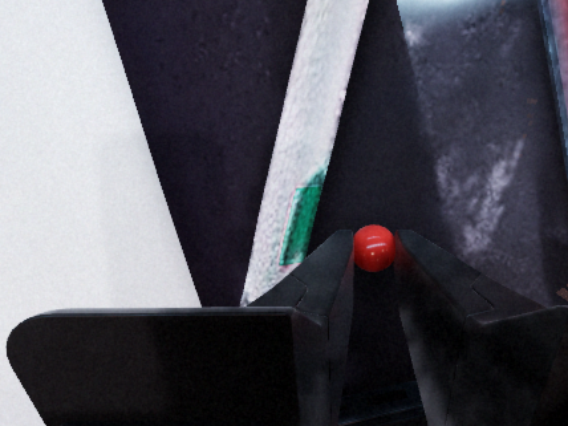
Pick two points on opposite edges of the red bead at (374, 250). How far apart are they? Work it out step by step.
Physical span ≈ 1.3 cm
Endpoints: (374, 224), (374, 271)
Span in pixels = 271 - 224 = 47 px
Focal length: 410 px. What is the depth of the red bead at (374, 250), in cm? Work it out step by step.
Distance from the camera = focal length · physical span / span in pixels = 410 · 1.3 / 47 = 11.3 cm
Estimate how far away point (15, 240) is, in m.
0.134
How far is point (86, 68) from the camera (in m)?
0.123
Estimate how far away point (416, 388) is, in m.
0.134
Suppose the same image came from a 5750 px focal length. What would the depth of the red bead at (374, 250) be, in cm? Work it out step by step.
Distance from the camera = focal length · physical span / span in pixels = 5750 · 1.3 / 47 = 159.0 cm
